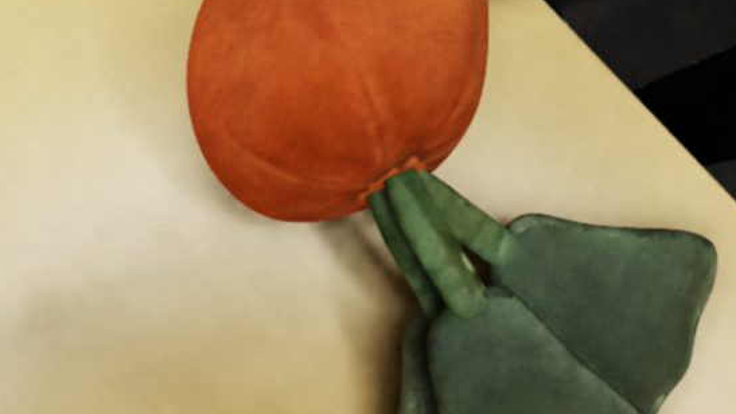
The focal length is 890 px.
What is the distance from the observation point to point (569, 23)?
42.03 inches

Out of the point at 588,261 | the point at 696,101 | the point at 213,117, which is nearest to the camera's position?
the point at 213,117

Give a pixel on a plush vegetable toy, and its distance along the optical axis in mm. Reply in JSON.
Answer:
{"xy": [335, 16], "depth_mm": 198}

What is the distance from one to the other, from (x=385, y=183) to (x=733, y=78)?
486mm

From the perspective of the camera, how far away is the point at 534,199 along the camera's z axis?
27.6 cm

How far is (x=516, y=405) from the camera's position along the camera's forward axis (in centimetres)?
24.0

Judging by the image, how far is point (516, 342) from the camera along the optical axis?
0.236 m

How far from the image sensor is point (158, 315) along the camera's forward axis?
26.1 centimetres

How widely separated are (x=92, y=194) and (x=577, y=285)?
0.142 meters

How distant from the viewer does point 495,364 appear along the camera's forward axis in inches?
9.27

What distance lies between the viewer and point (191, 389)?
0.261 meters

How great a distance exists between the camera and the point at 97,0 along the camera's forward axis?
0.263 meters

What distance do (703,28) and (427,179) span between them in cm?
97.1

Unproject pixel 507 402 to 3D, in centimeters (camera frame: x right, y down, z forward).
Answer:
(3.7, 5.2, 23.9)

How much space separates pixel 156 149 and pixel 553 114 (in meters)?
0.122

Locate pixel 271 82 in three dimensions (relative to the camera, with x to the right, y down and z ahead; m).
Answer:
(-0.022, -0.028, 0.201)

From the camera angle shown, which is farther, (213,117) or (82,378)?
(82,378)

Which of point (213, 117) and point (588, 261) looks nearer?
point (213, 117)
